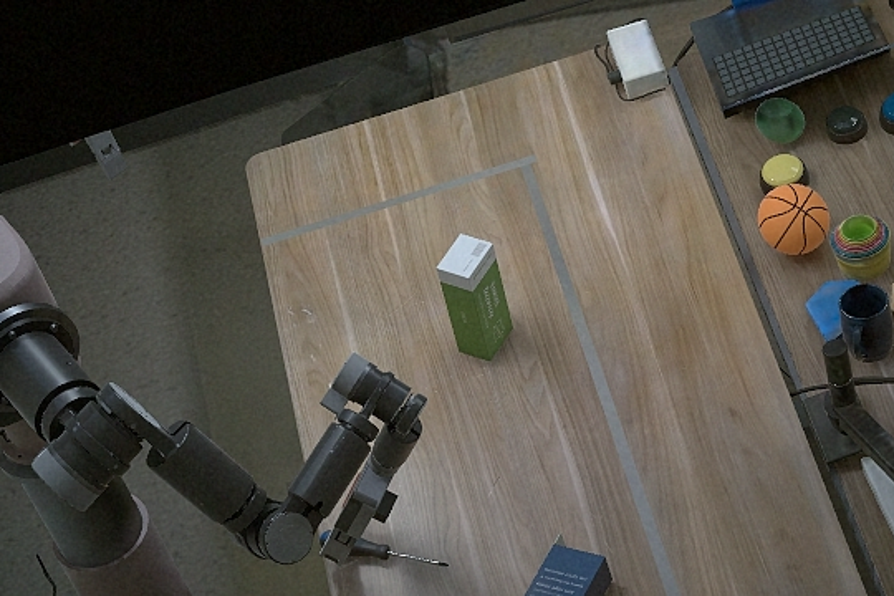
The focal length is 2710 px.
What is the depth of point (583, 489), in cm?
402.1
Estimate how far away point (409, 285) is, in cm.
438.8
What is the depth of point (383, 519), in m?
3.890
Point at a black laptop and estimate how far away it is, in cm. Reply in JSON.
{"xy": [818, 32], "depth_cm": 462.5}
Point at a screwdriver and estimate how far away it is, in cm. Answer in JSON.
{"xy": [368, 547], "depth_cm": 400.6}
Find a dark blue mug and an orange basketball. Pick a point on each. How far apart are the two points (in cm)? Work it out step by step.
Dark blue mug: pixel (866, 323), depth ≈ 406.2 cm
Orange basketball: pixel (780, 221), depth ≈ 424.4 cm
Difference across the image ≈ 19.5 cm
Depth difference = 424.4 - 406.2 = 18.2 cm
Straight-line distance = √(difference across the image² + depth difference²) = √(19.5² + 18.2²) = 26.7 cm
